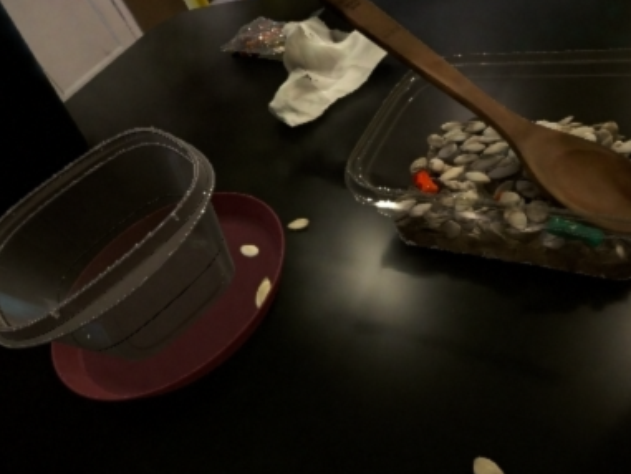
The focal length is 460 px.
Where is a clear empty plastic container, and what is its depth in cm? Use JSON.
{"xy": [72, 280], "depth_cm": 35.0}
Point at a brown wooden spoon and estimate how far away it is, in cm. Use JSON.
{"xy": [565, 159], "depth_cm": 25.7}
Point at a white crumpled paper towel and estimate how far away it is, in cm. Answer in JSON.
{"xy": [292, 101], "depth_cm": 44.7}
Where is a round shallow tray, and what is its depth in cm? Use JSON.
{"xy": [179, 368], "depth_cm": 30.2}
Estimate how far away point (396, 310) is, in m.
0.283
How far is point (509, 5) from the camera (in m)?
0.485
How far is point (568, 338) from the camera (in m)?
0.239
